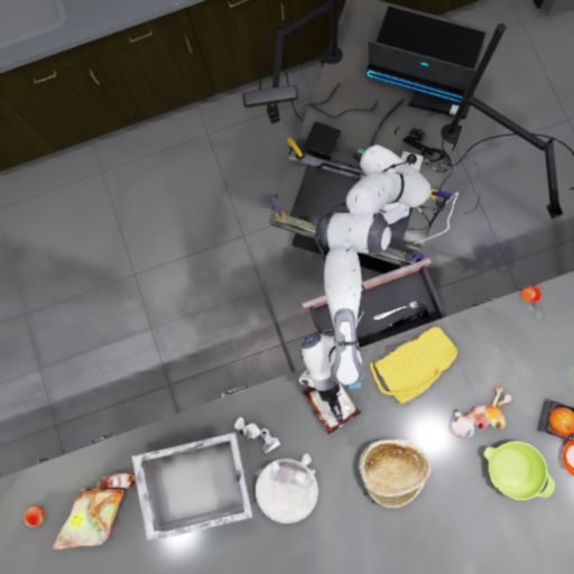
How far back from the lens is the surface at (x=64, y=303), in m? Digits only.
3.27
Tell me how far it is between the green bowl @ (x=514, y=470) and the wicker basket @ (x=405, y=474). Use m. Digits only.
0.37
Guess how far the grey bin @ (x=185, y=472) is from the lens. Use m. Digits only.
2.19
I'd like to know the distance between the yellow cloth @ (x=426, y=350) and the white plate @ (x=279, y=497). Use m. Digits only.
0.72
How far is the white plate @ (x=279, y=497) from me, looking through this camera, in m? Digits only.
2.15
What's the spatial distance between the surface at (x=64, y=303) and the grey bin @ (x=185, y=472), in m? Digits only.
1.47
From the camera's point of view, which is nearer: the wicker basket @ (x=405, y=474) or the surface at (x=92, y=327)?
wicker basket @ (x=405, y=474)
